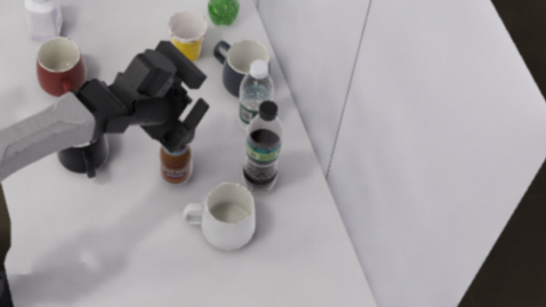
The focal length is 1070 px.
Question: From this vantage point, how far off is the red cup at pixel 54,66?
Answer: 2.02 m

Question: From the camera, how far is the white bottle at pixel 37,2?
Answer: 1.96 m

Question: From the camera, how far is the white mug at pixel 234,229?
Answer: 1.80 m

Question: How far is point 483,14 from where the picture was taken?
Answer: 1.18 m

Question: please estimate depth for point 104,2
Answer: 2.11 m

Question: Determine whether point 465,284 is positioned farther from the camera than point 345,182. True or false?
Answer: False

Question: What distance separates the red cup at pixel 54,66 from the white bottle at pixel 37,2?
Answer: 0.13 m

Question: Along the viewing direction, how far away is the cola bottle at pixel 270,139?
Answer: 1.76 m

